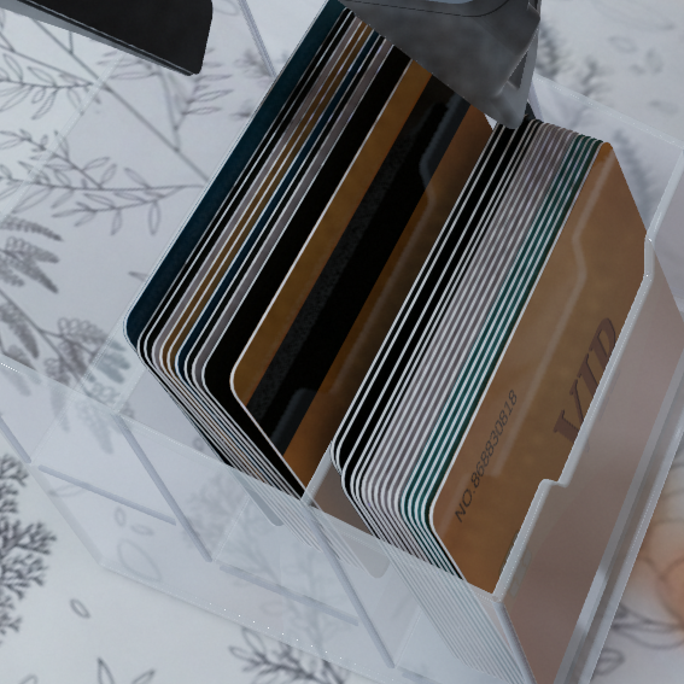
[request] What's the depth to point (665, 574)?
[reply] Seen from the camera, point (665, 574) lies at a depth of 29.9 cm.
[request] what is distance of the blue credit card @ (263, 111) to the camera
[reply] The blue credit card @ (263, 111) is at a depth of 27.5 cm.
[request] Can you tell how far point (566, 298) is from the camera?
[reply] Measured from the camera, point (566, 298) is 27.6 cm away.
